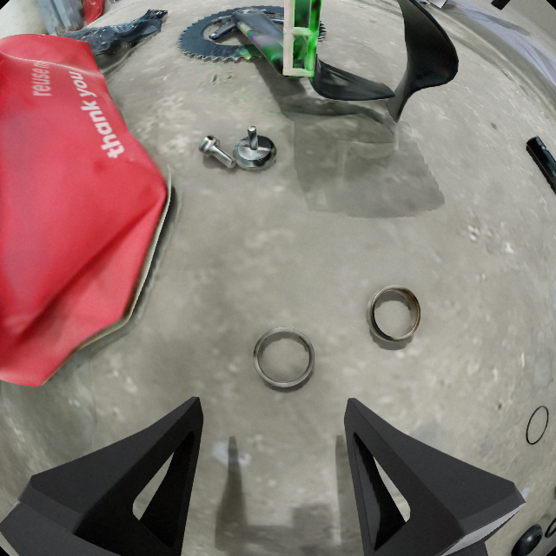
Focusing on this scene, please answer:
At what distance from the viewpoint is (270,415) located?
5.69 inches

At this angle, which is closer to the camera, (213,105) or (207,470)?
(207,470)

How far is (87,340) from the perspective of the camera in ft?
0.48

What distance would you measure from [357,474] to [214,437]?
0.10m

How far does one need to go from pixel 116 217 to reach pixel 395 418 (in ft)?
0.72

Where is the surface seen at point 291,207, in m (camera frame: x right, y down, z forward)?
(0.009, -0.047, 0.174)

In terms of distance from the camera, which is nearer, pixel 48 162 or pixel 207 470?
pixel 48 162

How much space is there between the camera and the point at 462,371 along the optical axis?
14.7cm

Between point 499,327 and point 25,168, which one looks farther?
point 499,327

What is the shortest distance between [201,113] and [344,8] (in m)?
0.35

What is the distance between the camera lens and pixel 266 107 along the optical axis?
0.20 metres

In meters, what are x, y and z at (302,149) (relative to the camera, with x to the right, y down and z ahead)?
(0.019, -0.097, 0.185)

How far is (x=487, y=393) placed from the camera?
0.14m

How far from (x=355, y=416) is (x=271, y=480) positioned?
0.10 meters

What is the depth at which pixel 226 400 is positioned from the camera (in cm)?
14.7

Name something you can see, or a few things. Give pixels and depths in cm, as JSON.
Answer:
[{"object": "silver metal hardware", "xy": [253, 145], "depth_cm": 17.2}, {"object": "long black tube", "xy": [536, 150], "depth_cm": 18.1}, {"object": "metal ring", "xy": [411, 330], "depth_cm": 14.6}, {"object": "bolt", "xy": [209, 141], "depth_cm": 17.0}]

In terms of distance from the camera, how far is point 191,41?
228 mm

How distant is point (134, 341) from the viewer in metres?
0.15
